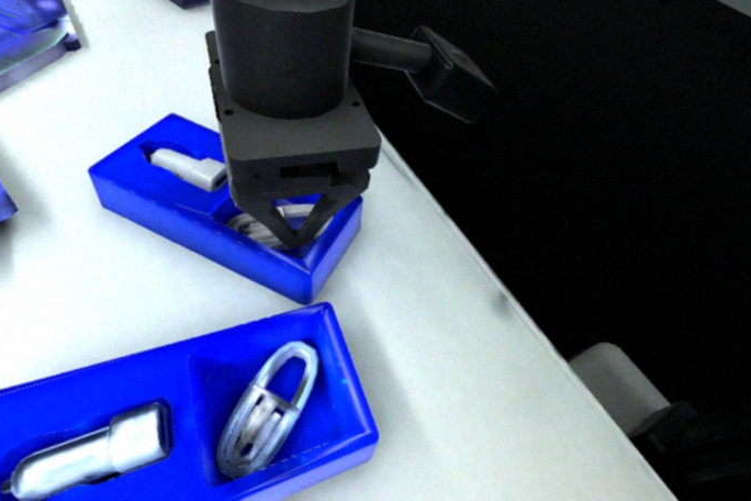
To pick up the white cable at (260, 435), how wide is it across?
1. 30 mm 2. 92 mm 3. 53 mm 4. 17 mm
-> 1
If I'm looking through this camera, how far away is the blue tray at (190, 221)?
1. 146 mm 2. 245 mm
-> 2
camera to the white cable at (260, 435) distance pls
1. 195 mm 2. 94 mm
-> 1
